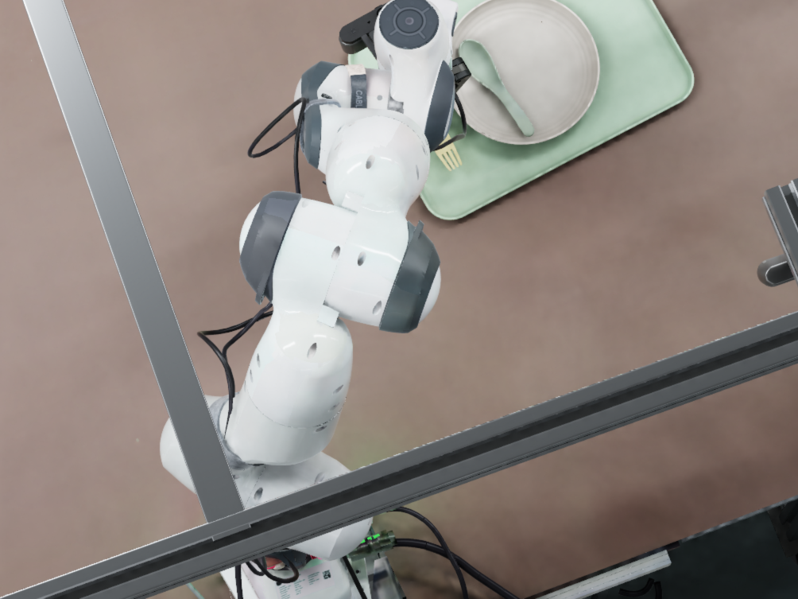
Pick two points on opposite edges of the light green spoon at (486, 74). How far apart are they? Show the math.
Real size ≈ 14.7 cm
Edge pixels: (464, 40), (528, 136)
Apparent size = √((528 − 464)² + (136 − 40)²) = 115 px
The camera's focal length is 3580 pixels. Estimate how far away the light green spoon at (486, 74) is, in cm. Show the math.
Depth = focal length × real size ÷ apparent size = 3580 × 14.7 ÷ 115 = 457.6 cm
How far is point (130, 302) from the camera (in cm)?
323.4
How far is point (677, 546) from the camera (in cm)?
437.0
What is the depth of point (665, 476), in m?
4.378
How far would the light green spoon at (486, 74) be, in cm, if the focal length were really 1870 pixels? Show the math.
Depth = focal length × real size ÷ apparent size = 1870 × 14.7 ÷ 115 = 239.0 cm
